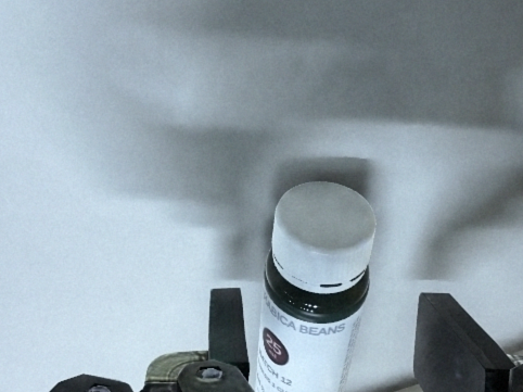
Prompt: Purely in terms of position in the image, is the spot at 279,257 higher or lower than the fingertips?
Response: Higher.

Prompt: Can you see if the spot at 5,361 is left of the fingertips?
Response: Yes.

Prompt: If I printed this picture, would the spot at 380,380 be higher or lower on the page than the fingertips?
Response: Lower.

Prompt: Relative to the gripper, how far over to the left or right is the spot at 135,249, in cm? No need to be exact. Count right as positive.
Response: -5

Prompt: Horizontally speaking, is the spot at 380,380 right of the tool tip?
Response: Yes.

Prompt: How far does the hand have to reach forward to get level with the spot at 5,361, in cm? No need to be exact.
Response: 3

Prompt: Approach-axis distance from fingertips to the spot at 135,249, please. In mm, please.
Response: 8

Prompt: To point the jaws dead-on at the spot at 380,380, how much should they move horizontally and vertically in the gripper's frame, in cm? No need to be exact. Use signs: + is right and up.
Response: 2, -4

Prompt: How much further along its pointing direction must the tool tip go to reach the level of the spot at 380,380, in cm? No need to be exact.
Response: 4

